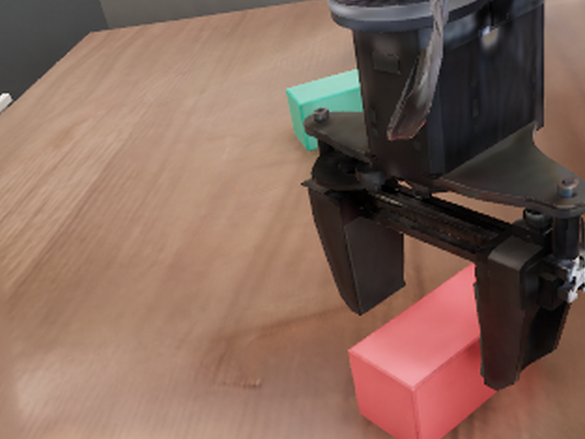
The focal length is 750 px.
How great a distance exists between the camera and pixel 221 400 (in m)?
0.266

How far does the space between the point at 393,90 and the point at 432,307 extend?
8.2 centimetres

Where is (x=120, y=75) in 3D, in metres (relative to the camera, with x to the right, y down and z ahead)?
(-0.136, -0.112, 0.618)

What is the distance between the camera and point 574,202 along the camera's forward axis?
0.564 feet

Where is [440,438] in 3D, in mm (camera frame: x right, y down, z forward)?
(47, 69, 230)

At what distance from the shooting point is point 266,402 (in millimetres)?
261

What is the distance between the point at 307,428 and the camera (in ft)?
0.807

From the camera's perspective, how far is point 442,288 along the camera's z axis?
0.252m

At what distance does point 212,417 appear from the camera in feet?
0.850

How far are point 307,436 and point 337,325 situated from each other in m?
0.058

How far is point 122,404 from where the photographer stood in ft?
0.900

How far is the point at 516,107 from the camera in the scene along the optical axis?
206 millimetres

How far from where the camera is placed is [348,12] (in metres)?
0.179

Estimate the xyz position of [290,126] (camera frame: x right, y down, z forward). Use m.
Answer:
(-0.001, -0.056, 0.468)
